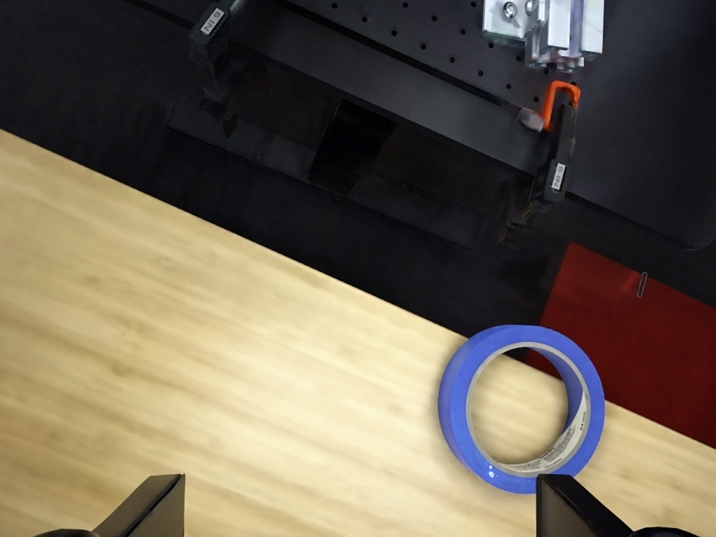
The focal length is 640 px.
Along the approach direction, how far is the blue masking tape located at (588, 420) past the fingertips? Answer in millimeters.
approximately 258 millimeters
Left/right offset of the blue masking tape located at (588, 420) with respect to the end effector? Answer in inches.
5.6 inches right
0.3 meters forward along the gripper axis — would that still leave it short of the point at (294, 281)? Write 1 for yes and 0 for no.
0
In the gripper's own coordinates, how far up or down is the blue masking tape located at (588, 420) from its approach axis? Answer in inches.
1.3 inches down
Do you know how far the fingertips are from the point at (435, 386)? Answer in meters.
approximately 0.272 meters
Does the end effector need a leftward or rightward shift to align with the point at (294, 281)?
left
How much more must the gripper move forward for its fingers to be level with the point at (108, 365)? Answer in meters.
approximately 0.233 meters
